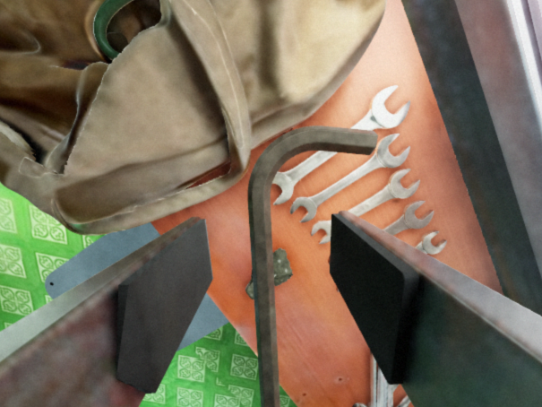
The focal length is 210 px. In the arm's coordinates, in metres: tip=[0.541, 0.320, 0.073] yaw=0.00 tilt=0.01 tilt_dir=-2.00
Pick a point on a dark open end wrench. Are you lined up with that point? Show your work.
Dark open end wrench: pixel (397, 226)
Where the gripper would land: (271, 237)
Offset right in the image ≈ 0.152 m
Offset up in the image ≈ -0.046 m (measured in the arm's xy plane; from this camera angle, the point appears above the landing spot)
Image right, in the arm's axes = (cos(yaw), sin(yaw)) = (cos(0.00), sin(0.00)) = (1.000, 0.000)
Image up, in the arm's axes = (-sin(yaw), cos(yaw)) = (0.000, 1.000)
Move = offset right × image right + offset up × image up = 0.152 × (1.000, 0.000) + (-0.046) × (0.000, 1.000) = (0.152, -0.046) m
Target = tip + move = (0.541, 0.320) + (0.152, -0.046) = (0.693, 0.274) m
Distance to move = √(0.152² + (-0.046)²) = 0.159 m
Lined up (within 0.02 m)? 0.159 ≥ 0.02, so no
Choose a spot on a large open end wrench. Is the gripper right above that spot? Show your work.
Large open end wrench: pixel (367, 123)
Where the gripper would land: (271, 237)
Offset right in the image ≈ 0.105 m
Offset up in the image ≈ 0.071 m
Image right, in the arm's axes = (cos(yaw), sin(yaw)) = (cos(0.00), sin(0.00)) = (1.000, 0.000)
Image up, in the arm's axes = (-sin(yaw), cos(yaw)) = (0.000, 1.000)
Move = offset right × image right + offset up × image up = 0.105 × (1.000, 0.000) + 0.071 × (0.000, 1.000) = (0.105, 0.071) m
Target = tip + move = (0.541, 0.320) + (0.105, 0.071) = (0.646, 0.391) m
Distance to move = √(0.105² + 0.071²) = 0.127 m
Lined up (within 0.02 m)? 0.127 ≥ 0.02, so no
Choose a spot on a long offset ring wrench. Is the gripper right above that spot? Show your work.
Long offset ring wrench: pixel (373, 381)
Where the gripper would land: (271, 237)
Offset right in the image ≈ 0.138 m
Offset up in the image ≈ -0.282 m
Image right, in the arm's axes = (cos(yaw), sin(yaw)) = (cos(0.00), sin(0.00)) = (1.000, 0.000)
Image up, in the arm's axes = (-sin(yaw), cos(yaw)) = (0.000, 1.000)
Move = offset right × image right + offset up × image up = 0.138 × (1.000, 0.000) + (-0.282) × (0.000, 1.000) = (0.138, -0.282) m
Target = tip + move = (0.541, 0.320) + (0.138, -0.282) = (0.679, 0.038) m
Distance to move = √(0.138² + (-0.282)²) = 0.314 m
Lined up (within 0.02 m)? 0.314 ≥ 0.02, so no
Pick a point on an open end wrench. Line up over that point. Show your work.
Open end wrench: pixel (390, 194)
Where the gripper would land: (271, 237)
Offset right in the image ≈ 0.139 m
Offset up in the image ≈ -0.006 m (measured in the arm's xy plane; from this camera angle, the point appears above the landing spot)
Image right, in the arm's axes = (cos(yaw), sin(yaw)) = (cos(0.00), sin(0.00)) = (1.000, 0.000)
Image up, in the arm's axes = (-sin(yaw), cos(yaw)) = (0.000, 1.000)
Move = offset right × image right + offset up × image up = 0.139 × (1.000, 0.000) + (-0.006) × (0.000, 1.000) = (0.139, -0.006) m
Target = tip + move = (0.541, 0.320) + (0.139, -0.006) = (0.680, 0.314) m
Distance to move = √(0.139² + (-0.006)²) = 0.139 m
Lined up before the move (within 0.02 m)? 0.139 ≥ 0.02, so no
